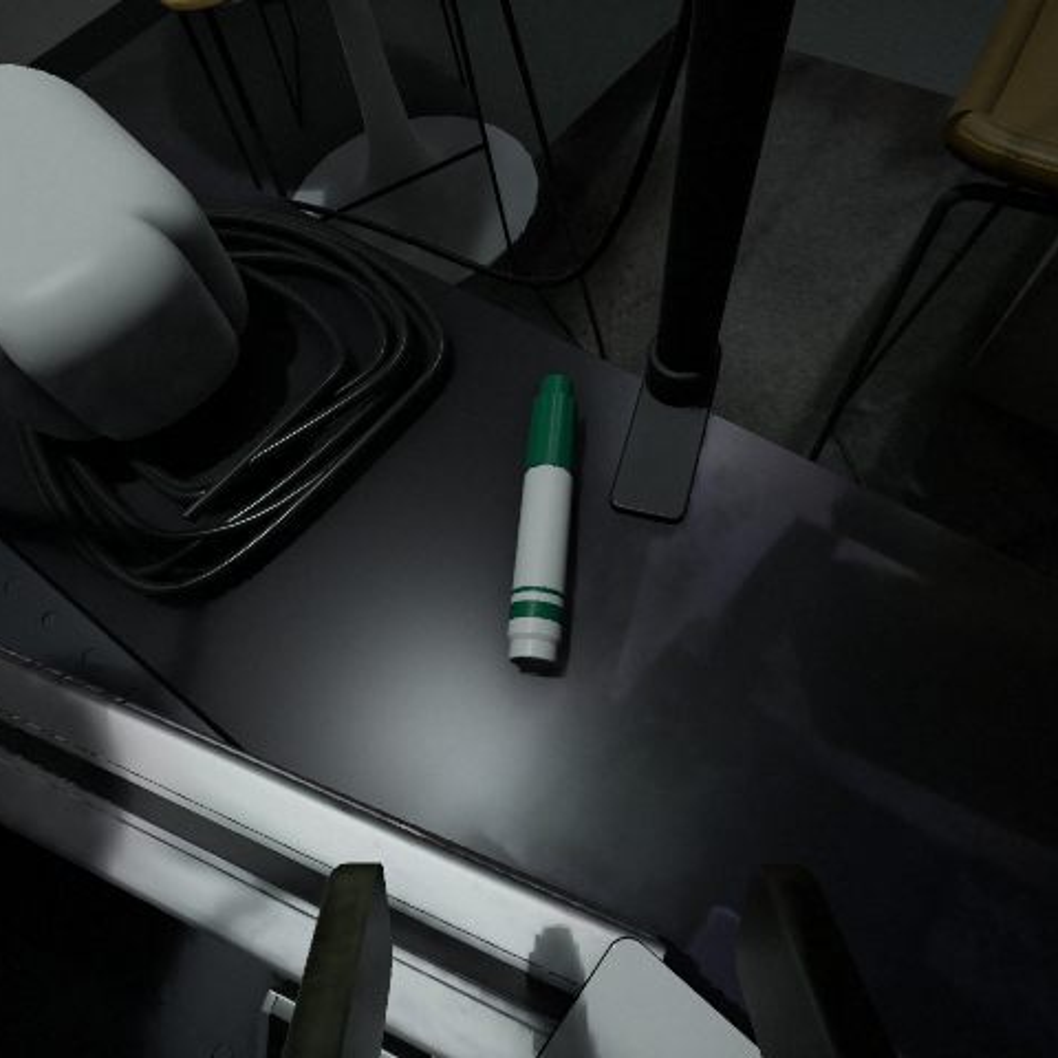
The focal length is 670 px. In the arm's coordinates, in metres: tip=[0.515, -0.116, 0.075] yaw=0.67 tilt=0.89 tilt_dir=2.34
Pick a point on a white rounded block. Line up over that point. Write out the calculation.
White rounded block: pixel (100, 250)
Going straight down, the gripper lands at: (584, 865)
Error right in the image ≈ -0.152 m
Error up in the image ≈ 0.185 m
Image right, in the arm's axes = (cos(yaw), sin(yaw)) = (cos(0.67), sin(0.67)) = (0.784, 0.621)
Image up, in the arm's axes = (-sin(yaw), cos(yaw)) = (-0.621, 0.784)
Move = error right × image right + error up × image up = -0.152 × (0.784, 0.621) + 0.185 × (-0.621, 0.784) = (-0.234, 0.051) m
New position = tip + move = (0.515, -0.116) + (-0.234, 0.051) = (0.281, -0.065) m
Distance to move = √((-0.234)² + 0.051²) = 0.239 m
Lined up before moving (within 0.02 m)? 0.239 ≥ 0.02, so no
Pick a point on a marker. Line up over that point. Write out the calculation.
Marker: pixel (538, 554)
Going straight down, the gripper lands at: (584, 865)
Error right in the image ≈ -0.012 m
Error up in the image ≈ 0.096 m
Image right, in the arm's axes = (cos(yaw), sin(yaw)) = (cos(0.67), sin(0.67)) = (0.784, 0.621)
Image up, in the arm's axes = (-sin(yaw), cos(yaw)) = (-0.621, 0.784)
Move = error right × image right + error up × image up = -0.012 × (0.784, 0.621) + 0.096 × (-0.621, 0.784) = (-0.069, 0.068) m
New position = tip + move = (0.515, -0.116) + (-0.069, 0.068) = (0.446, -0.048) m
Distance to move = √((-0.069)² + 0.068²) = 0.097 m
Lined up before moving (within 0.02 m)? 0.097 ≥ 0.02, so no
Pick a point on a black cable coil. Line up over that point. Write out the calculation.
Black cable coil: pixel (320, 258)
Going straight down, the gripper lands at: (584, 865)
Error right in the image ≈ -0.115 m
Error up in the image ≈ 0.259 m
Image right, in the arm's axes = (cos(yaw), sin(yaw)) = (cos(0.67), sin(0.67)) = (0.784, 0.621)
Image up, in the arm's axes = (-sin(yaw), cos(yaw)) = (-0.621, 0.784)
Move = error right × image right + error up × image up = -0.115 × (0.784, 0.621) + 0.259 × (-0.621, 0.784) = (-0.251, 0.132) m
New position = tip + move = (0.515, -0.116) + (-0.251, 0.132) = (0.264, 0.016) m
Distance to move = √((-0.251)² + 0.132²) = 0.284 m
Lined up before moving (within 0.02 m)? 0.284 ≥ 0.02, so no
